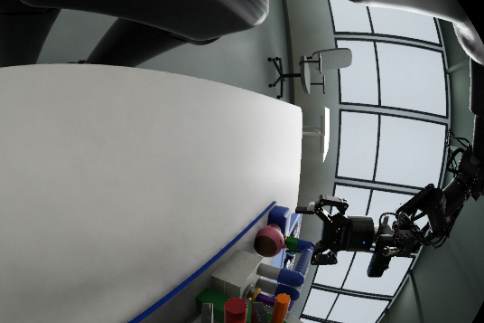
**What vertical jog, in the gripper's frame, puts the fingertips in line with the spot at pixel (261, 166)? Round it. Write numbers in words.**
Five inches up.

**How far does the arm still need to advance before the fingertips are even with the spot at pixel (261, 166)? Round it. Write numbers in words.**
Nine inches.

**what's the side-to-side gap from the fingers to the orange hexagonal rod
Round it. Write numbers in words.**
Two inches to the right.

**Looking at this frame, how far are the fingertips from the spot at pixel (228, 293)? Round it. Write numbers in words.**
Four inches.

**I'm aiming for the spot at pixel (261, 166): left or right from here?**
Right.

